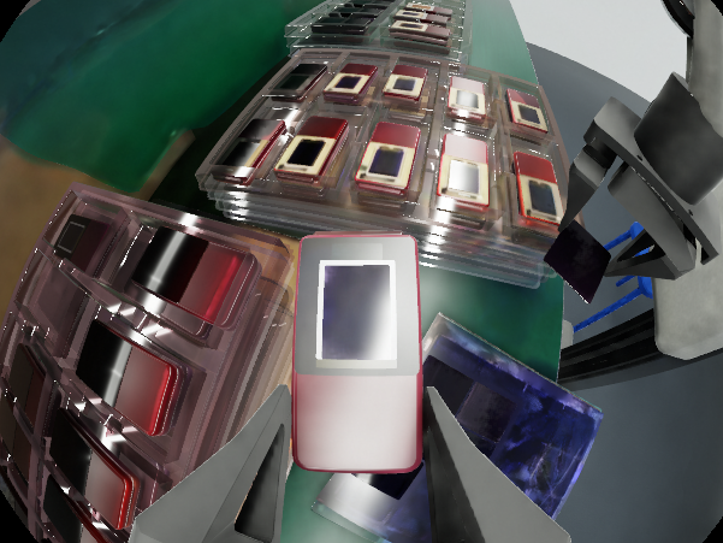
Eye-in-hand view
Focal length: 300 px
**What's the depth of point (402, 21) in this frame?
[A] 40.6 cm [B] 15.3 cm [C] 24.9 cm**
A

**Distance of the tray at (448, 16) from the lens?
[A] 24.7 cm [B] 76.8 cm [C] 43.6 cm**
C

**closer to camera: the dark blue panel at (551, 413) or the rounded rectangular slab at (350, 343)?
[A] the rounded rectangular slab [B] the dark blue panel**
A

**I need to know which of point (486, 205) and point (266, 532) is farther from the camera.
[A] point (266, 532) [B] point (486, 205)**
B

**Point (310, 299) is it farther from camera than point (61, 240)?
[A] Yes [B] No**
B

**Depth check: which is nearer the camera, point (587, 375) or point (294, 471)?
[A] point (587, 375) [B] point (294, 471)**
B

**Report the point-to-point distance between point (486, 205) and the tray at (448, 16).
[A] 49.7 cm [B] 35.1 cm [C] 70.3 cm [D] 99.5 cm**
A

